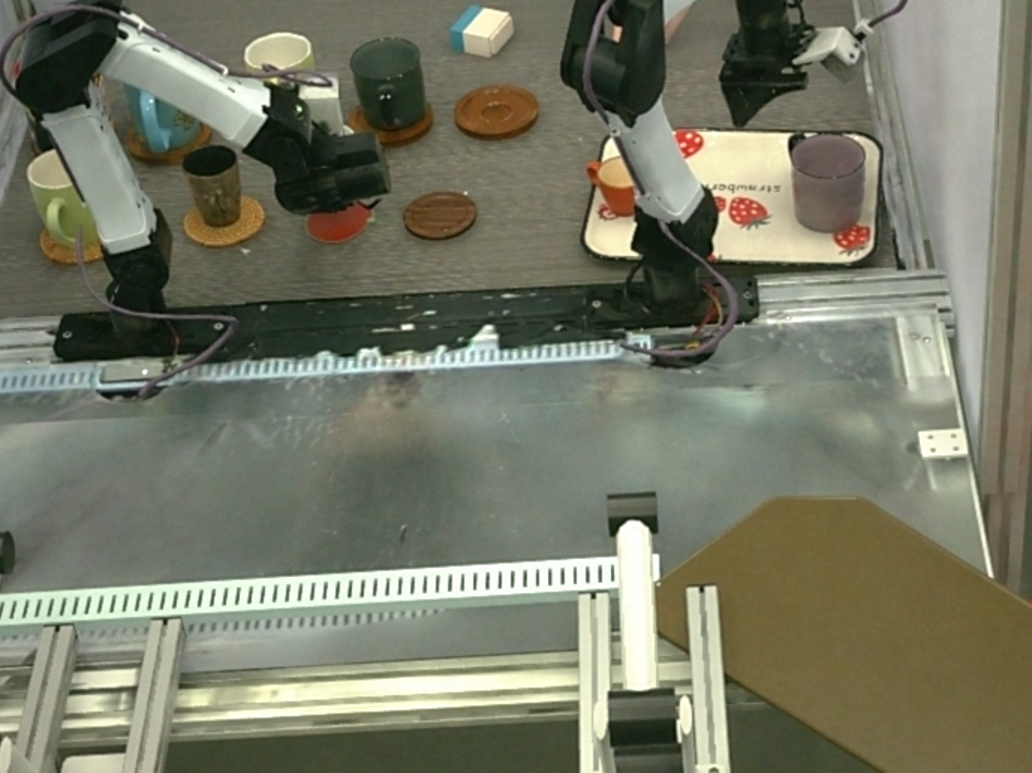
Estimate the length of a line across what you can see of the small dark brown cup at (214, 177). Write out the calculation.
True size ≈ 10.2 cm
Endpoints: (203, 145), (230, 225)
Size in pixels = sqrt((230 - 203)^2 + (225 - 145)^2) = 84 px
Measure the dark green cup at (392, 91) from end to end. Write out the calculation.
True size ≈ 12.1 cm
Endpoints: (380, 39), (401, 130)
Size in pixels = sqrt((401 - 380)^2 + (130 - 39)^2) = 93 px
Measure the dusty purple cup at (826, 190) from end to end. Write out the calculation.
True size ≈ 12.0 cm
Endpoints: (826, 133), (826, 233)
Size in pixels = 233 - 133 = 100 px
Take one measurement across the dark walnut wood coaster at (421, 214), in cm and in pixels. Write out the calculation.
True size ≈ 9.1 cm
Endpoints: (403, 216), (477, 216)
Size in pixels = 477 - 403 = 74 px
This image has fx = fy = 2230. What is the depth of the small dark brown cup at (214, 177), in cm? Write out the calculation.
Depth = focal length * true size / size in pixels = 2230 * 10.2 / 84 = 270.8 cm
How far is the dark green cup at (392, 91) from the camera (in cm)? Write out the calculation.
Depth = focal length * true size / size in pixels = 2230 * 12.1 / 93 = 290.1 cm
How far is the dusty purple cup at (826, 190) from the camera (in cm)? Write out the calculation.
Depth = focal length * true size / size in pixels = 2230 * 12.0 / 100 = 267.6 cm
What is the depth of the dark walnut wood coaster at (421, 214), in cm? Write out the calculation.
Depth = focal length * true size / size in pixels = 2230 * 9.1 / 74 = 274.2 cm
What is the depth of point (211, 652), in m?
2.19
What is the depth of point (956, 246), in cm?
249.0
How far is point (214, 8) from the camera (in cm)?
311.3
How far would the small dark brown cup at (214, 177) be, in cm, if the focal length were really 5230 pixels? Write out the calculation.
Depth = focal length * true size / size in pixels = 5230 * 10.2 / 84 = 635.1 cm
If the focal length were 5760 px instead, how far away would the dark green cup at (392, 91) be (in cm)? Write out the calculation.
Depth = focal length * true size / size in pixels = 5760 * 12.1 / 93 = 749.4 cm
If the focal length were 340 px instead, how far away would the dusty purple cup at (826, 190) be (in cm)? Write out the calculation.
Depth = focal length * true size / size in pixels = 340 * 12.0 / 100 = 40.8 cm
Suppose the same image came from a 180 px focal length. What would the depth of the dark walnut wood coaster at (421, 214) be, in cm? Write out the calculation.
Depth = focal length * true size / size in pixels = 180 * 9.1 / 74 = 22.1 cm
